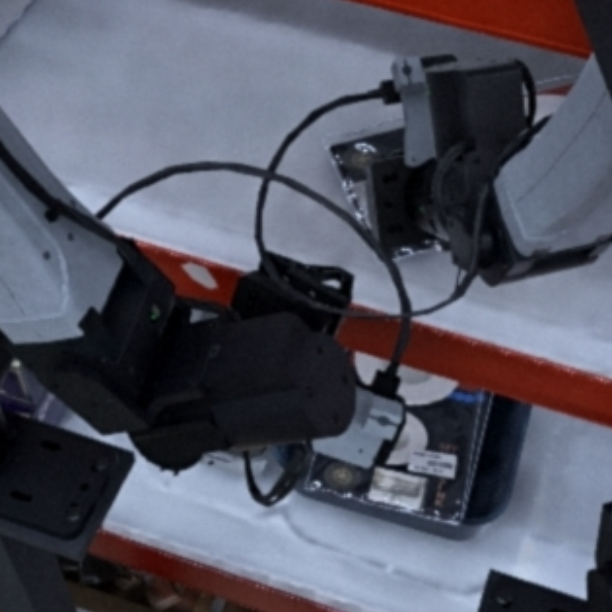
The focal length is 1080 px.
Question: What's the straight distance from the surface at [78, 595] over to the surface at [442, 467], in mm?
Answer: roughly 544mm

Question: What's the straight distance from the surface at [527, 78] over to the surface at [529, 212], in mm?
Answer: Around 163mm, point to point.

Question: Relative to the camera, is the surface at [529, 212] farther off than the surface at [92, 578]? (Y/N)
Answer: N

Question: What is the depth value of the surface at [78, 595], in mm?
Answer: 1326mm or so.

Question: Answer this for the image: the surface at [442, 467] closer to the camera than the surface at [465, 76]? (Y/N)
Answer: N

